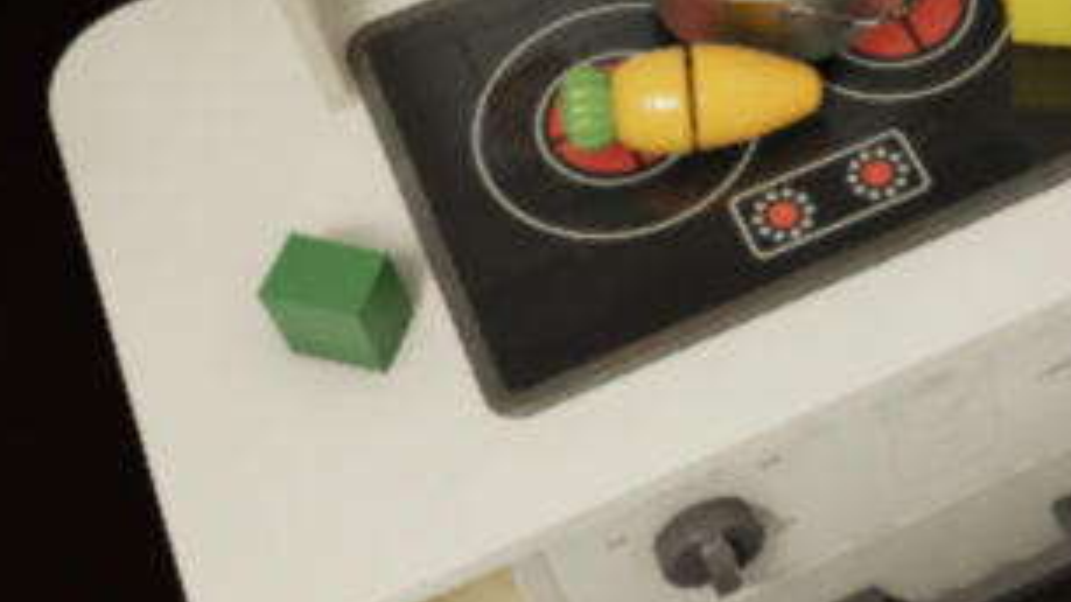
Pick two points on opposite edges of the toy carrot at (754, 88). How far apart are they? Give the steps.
True size: about 3.0 cm
Endpoints: (754, 49), (754, 135)
Size in the image = 135 - 49 = 86 px
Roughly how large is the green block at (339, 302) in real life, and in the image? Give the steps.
True size: about 5.3 cm
Endpoints: (262, 284), (412, 319)
Size in the image = sqrt((412 - 262)^2 + (319 - 284)^2) = 154 px
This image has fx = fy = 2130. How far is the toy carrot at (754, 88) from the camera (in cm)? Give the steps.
Depth = focal length * true size / size in the image = 2130 * 3.0 / 86 = 74.3 cm
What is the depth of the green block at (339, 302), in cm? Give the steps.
Depth = focal length * true size / size in the image = 2130 * 5.3 / 154 = 73.3 cm
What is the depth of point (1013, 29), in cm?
78.3
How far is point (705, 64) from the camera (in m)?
0.748
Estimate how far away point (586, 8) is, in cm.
81.9
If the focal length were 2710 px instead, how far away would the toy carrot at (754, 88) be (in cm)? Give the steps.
Depth = focal length * true size / size in the image = 2710 * 3.0 / 86 = 94.5 cm
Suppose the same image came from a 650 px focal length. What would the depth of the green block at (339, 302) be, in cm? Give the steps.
Depth = focal length * true size / size in the image = 650 * 5.3 / 154 = 22.4 cm
